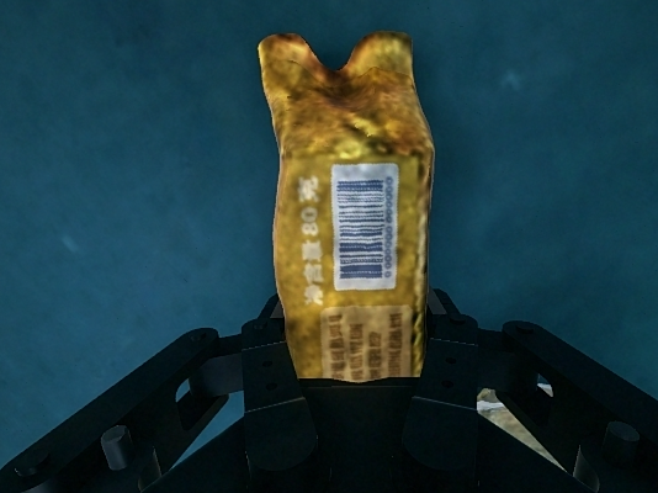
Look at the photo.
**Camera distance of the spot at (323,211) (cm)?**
That's 10.3 centimeters.

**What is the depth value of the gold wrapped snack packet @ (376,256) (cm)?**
That's 10.6 centimeters.

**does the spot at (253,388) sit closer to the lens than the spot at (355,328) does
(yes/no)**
yes

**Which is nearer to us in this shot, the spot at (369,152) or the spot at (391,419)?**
That's the spot at (391,419).

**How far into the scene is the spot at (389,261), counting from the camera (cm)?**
Its depth is about 10.6 centimeters.

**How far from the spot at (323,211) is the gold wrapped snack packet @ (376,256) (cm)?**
Around 2.1 centimeters.

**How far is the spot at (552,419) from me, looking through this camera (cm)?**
Maybe 8.4 centimeters.

